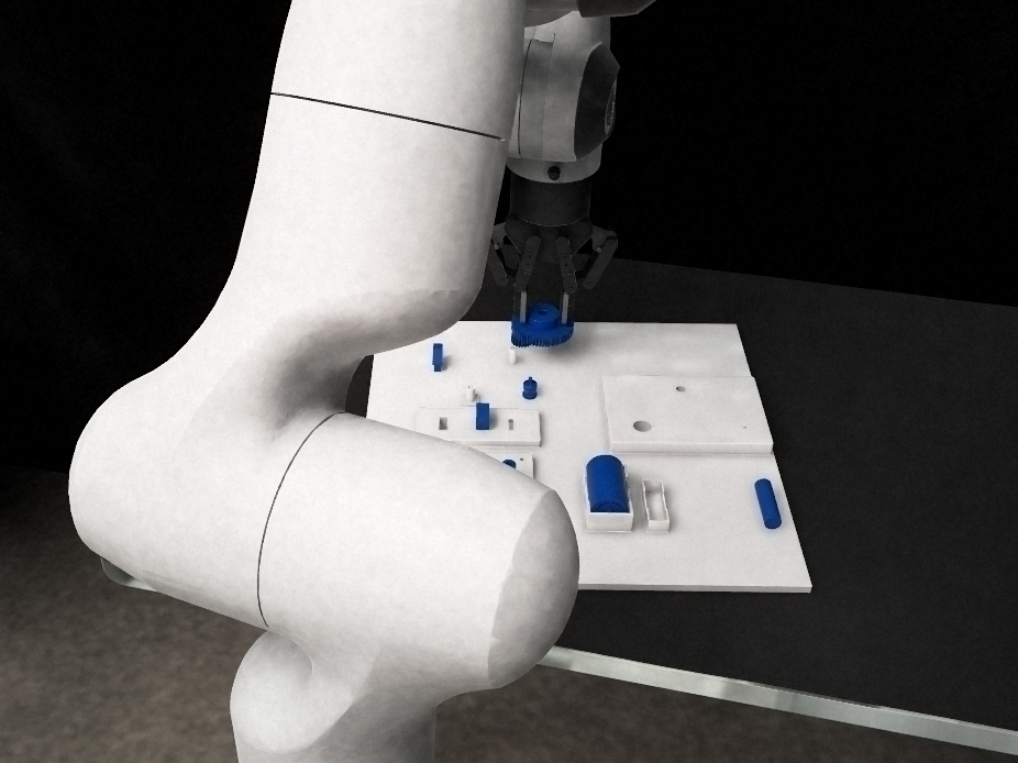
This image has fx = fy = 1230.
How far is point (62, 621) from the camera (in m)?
2.022
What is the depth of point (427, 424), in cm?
116.9
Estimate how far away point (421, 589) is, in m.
0.520
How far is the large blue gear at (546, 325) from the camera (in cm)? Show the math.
Physical size: about 6.2 cm
Opposite edges: (511, 325), (573, 325)
Apparent size = 573 - 511 = 62 px
Depth = focal length * physical size / apparent size = 1230 * 6.2 / 62 = 123.0 cm
